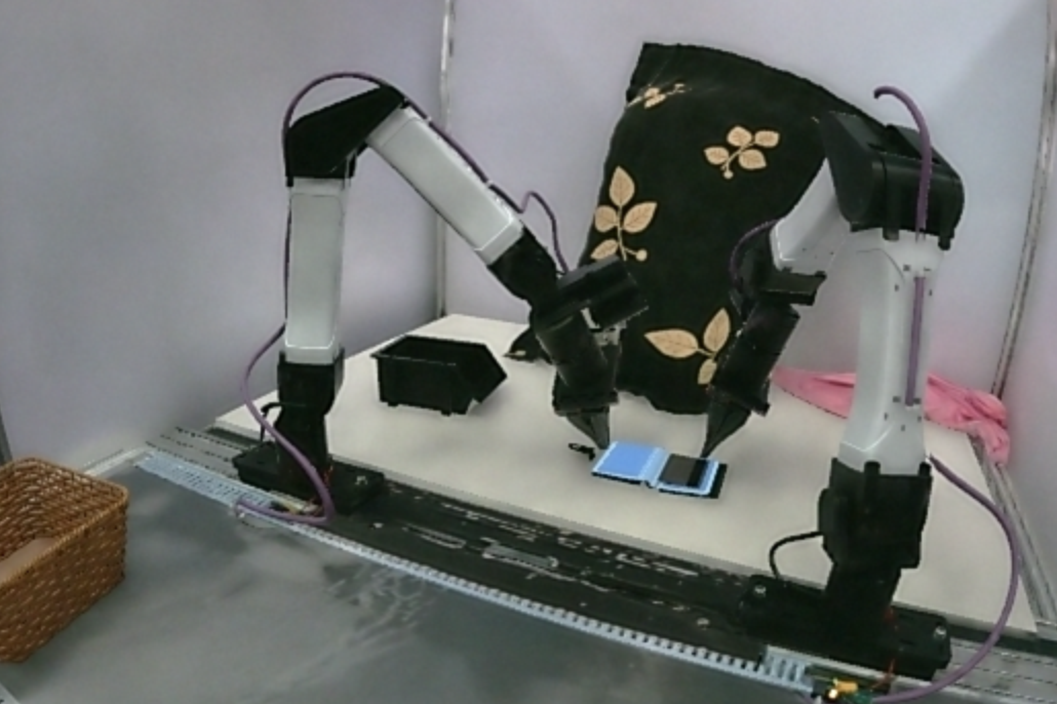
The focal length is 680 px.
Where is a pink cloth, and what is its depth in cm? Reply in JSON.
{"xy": [961, 411], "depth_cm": 106.9}
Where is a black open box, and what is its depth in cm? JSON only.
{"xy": [401, 364], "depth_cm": 98.5}
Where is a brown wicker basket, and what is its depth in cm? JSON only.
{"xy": [74, 565], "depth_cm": 49.6}
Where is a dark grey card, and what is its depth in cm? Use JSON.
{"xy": [690, 475], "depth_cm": 83.7}
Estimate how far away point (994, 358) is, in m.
1.10
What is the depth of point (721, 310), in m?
1.03
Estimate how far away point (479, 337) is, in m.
1.36
